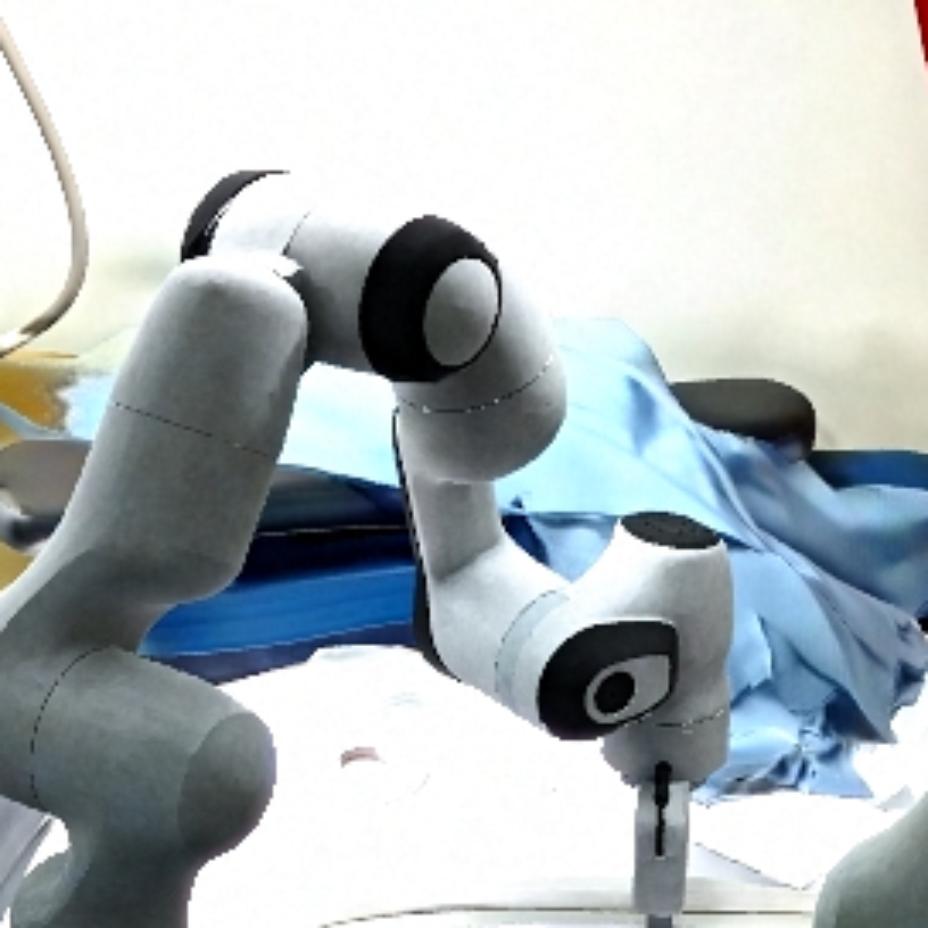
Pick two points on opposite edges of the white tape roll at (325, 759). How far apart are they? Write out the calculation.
True size: about 9.0 cm
Edges: (304, 767), (429, 767)
Apparent size = 429 - 304 = 125 px
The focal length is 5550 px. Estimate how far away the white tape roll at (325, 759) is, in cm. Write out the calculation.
Distance = focal length * true size / apparent size = 5550 * 9.0 / 125 = 399.6 cm
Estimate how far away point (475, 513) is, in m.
3.709
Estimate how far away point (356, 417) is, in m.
4.147
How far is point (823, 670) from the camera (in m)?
4.044
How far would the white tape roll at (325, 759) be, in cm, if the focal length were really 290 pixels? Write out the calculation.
Distance = focal length * true size / apparent size = 290 * 9.0 / 125 = 20.9 cm
